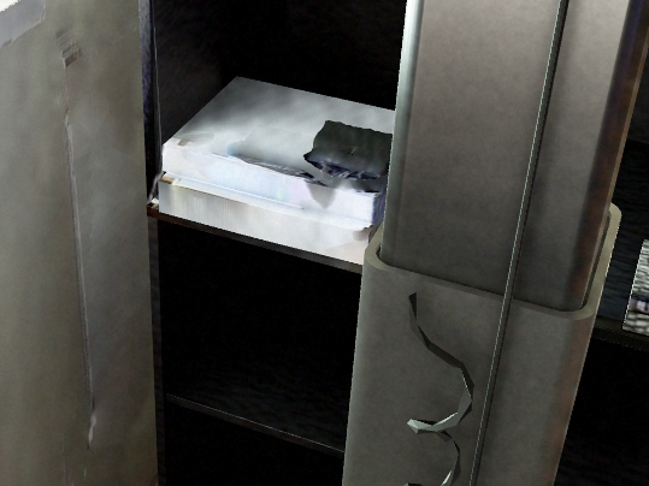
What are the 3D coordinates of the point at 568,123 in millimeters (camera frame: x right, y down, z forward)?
(137, -67, 606)

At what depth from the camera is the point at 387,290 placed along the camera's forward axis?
70.3 centimetres

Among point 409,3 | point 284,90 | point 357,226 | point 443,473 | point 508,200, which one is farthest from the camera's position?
point 284,90

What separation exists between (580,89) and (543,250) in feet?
0.359

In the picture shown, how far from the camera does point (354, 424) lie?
0.782m

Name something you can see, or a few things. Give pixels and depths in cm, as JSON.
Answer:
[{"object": "dark grey bag", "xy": [341, 154], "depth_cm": 125.8}]

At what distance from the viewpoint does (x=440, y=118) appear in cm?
63.3

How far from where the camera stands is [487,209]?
25.78 inches

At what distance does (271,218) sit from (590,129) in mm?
695

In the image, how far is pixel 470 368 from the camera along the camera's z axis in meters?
0.713

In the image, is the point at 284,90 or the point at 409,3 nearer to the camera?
the point at 409,3

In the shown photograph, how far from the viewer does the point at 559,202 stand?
2.082 feet

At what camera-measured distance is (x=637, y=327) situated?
1180 mm

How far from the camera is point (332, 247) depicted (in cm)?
125.8

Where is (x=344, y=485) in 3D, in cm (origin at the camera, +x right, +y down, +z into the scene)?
(1.5, 18.5, 82.4)

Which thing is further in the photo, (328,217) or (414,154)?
(328,217)

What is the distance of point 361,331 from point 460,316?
76 millimetres

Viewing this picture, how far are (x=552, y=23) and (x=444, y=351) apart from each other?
21.9cm
